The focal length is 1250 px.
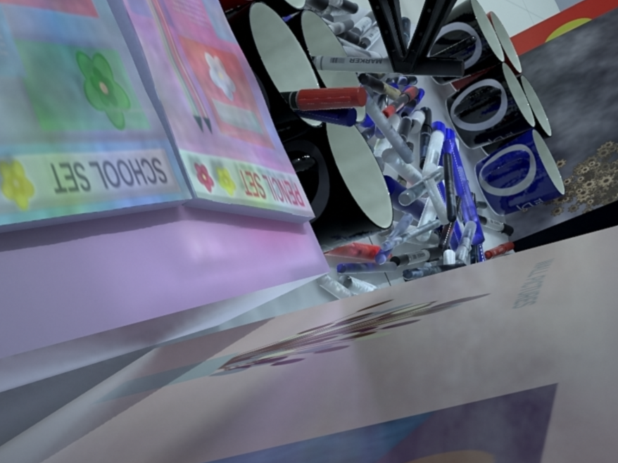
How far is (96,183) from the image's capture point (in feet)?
1.683

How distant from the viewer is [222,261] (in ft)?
1.985

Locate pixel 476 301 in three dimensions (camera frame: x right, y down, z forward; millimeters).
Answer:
(71, 30, 527)

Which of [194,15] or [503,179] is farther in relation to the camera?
[503,179]

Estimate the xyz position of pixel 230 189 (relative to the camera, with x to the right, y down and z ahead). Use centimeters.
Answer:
(-4.0, -2.1, 62.9)

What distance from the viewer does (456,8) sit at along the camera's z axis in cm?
158.7

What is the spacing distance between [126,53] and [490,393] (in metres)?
0.294

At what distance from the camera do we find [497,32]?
1728mm

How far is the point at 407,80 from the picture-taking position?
1.441m

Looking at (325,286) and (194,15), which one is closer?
(194,15)

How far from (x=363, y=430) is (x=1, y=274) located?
5.85 inches

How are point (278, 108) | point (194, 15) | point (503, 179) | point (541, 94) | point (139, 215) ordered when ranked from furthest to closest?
point (541, 94) > point (503, 179) > point (278, 108) > point (194, 15) > point (139, 215)

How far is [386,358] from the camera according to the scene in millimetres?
469

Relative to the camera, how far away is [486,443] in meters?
0.322

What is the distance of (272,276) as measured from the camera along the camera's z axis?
0.650 meters

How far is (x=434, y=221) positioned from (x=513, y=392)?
826 mm

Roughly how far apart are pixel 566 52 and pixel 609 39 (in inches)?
2.69

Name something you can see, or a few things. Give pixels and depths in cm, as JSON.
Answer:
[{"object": "mug", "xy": [526, 184], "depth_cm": 155.5}, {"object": "pink organiser box", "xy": [177, 256], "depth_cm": 56.6}]
